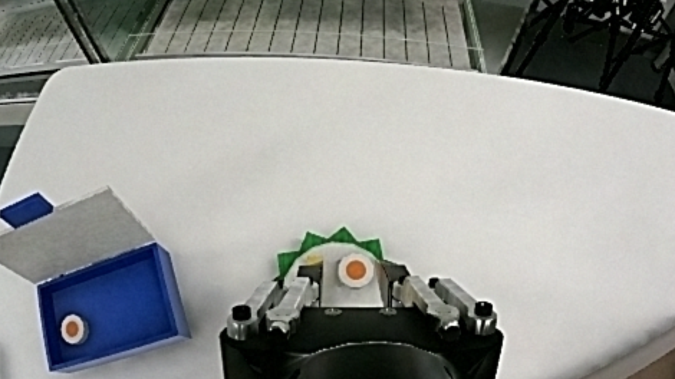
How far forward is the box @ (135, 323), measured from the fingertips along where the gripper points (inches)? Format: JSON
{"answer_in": 1.4}

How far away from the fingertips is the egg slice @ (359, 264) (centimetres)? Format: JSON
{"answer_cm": 3.6}

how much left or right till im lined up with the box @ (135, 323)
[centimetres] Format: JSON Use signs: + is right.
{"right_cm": -16.5}

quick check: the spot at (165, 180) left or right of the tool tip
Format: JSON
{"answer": "left"}

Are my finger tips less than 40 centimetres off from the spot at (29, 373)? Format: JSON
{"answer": true}

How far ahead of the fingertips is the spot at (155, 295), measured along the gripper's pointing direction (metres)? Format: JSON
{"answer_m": 0.048}

